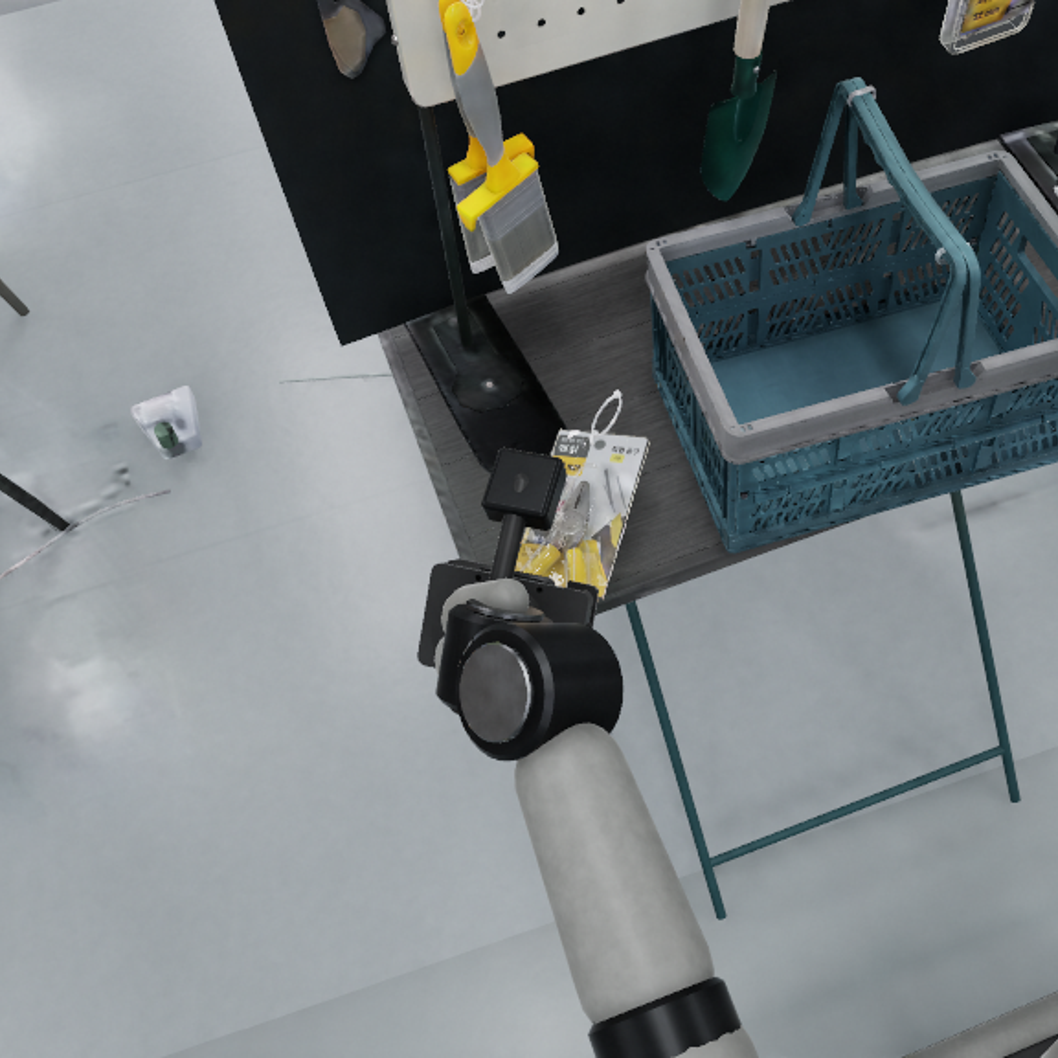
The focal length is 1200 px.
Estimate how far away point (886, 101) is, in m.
1.080
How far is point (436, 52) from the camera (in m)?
0.813
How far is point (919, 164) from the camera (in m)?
1.155
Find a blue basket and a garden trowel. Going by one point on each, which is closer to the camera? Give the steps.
Blue basket: at (777, 401), depth ≈ 100.7 cm
Garden trowel: at (750, 112), depth ≈ 85.5 cm
Depths: 85.5 < 100.7
Closer to the camera: garden trowel
